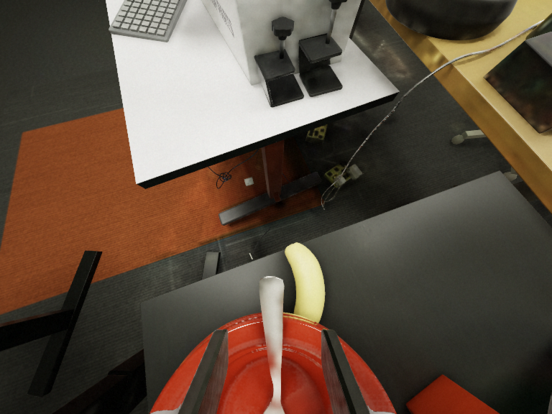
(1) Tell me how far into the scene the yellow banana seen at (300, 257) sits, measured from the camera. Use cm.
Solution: 16.9
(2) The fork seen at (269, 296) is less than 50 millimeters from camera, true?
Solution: No
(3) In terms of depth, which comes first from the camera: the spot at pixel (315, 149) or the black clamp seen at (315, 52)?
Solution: black clamp seen at (315, 52)
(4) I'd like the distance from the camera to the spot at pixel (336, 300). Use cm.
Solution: 18.0
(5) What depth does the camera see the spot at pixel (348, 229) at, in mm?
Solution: 205
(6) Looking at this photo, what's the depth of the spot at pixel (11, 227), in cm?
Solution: 94.9
